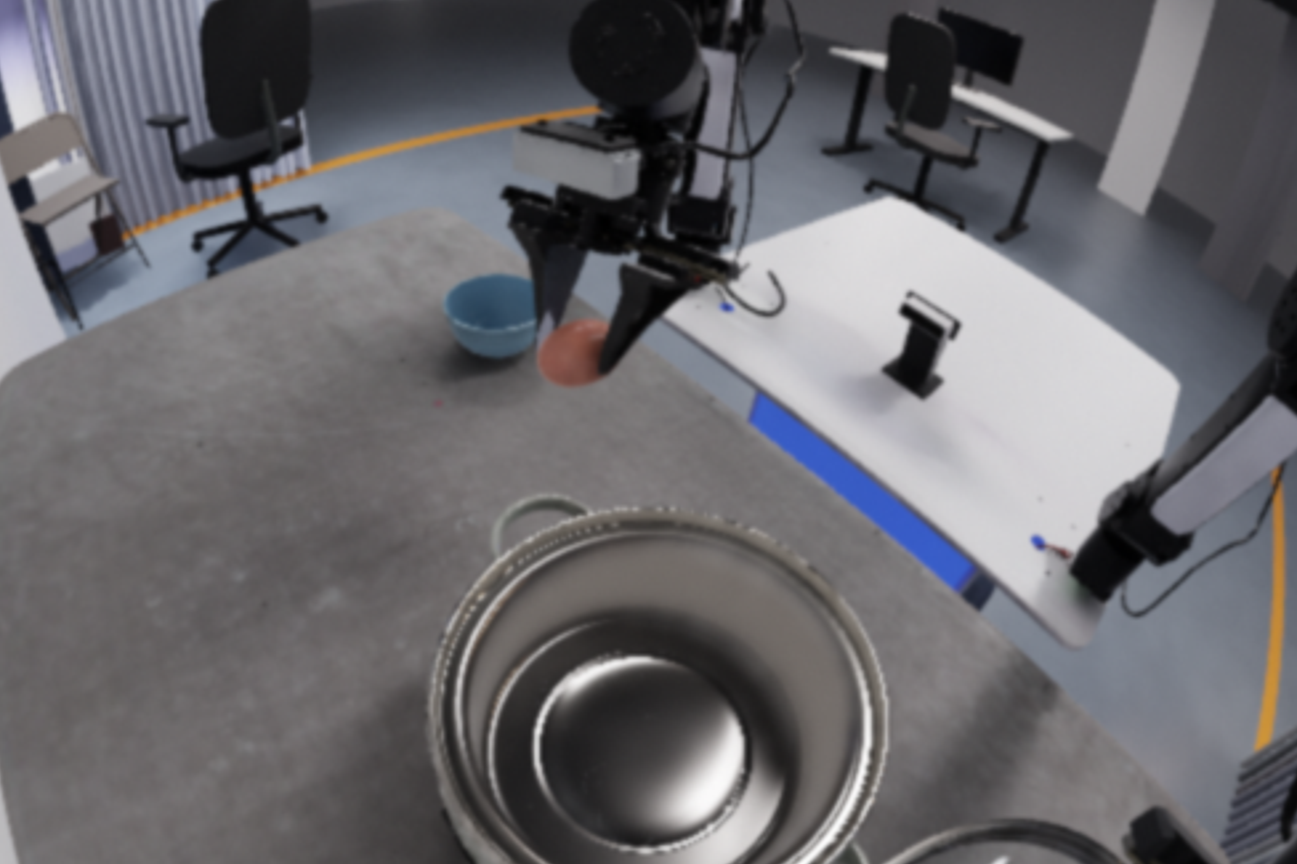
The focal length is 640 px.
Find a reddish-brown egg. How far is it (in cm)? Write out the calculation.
Pixel: (567, 344)
Edges: (572, 321), (572, 388)
Span in the image = 388 − 321 = 67 px
True span ≈ 4.2 cm
Depth = focal length × true span ÷ span in the image = 640 × 4.2 ÷ 67 = 40.1 cm
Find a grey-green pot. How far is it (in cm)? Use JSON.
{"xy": [609, 689], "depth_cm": 38.5}
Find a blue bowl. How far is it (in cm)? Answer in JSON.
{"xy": [508, 299], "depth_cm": 73.4}
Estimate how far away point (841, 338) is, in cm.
74.8
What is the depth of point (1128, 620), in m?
1.279
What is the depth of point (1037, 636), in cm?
126.8
